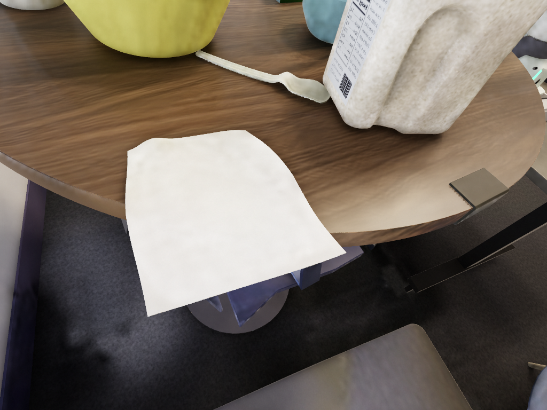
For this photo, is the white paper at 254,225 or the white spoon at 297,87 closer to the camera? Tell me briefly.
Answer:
The nearer one is the white paper.
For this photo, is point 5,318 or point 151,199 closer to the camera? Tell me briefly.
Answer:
The nearer one is point 151,199.
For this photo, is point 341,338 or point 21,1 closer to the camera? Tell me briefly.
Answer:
The nearer one is point 21,1.
